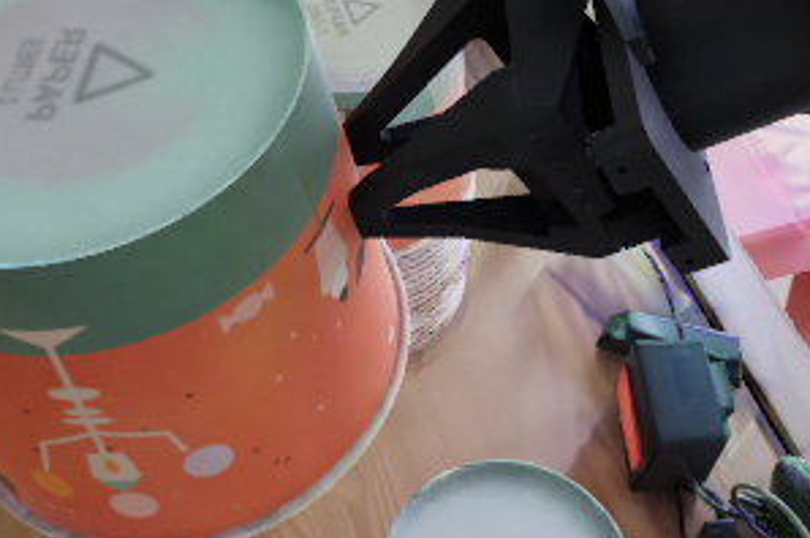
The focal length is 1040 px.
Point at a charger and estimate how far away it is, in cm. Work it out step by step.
Position in the image: (661, 427)
Opposite edges: (675, 340), (675, 482)
Size in pixels = 482 - 340 = 142 px
True size ~ 9.3 cm
Distance from the camera = focal length * true size / size in pixels = 1040 * 9.3 / 142 = 68.1 cm
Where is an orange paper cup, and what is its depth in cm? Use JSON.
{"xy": [69, 316], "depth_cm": 24.3}
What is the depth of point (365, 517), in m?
0.68
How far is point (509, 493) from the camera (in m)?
0.56
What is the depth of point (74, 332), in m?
0.25
